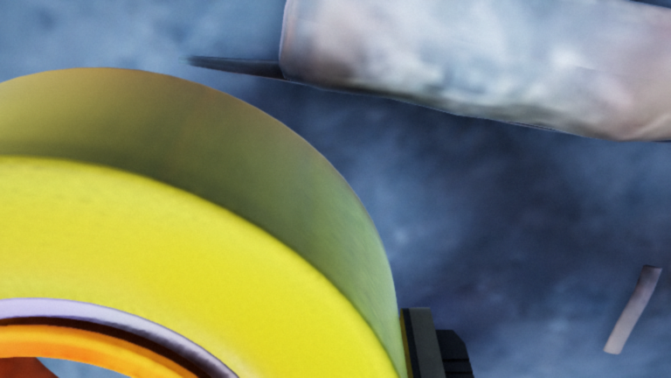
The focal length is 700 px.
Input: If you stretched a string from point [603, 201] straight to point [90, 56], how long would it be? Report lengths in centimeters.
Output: Best guess: 19.0 cm.
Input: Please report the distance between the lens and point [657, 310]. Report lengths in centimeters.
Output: I'd say 28.6 cm.
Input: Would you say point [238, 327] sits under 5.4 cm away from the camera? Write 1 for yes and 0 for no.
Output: 0
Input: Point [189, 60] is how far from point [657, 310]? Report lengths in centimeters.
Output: Best guess: 20.9 cm.
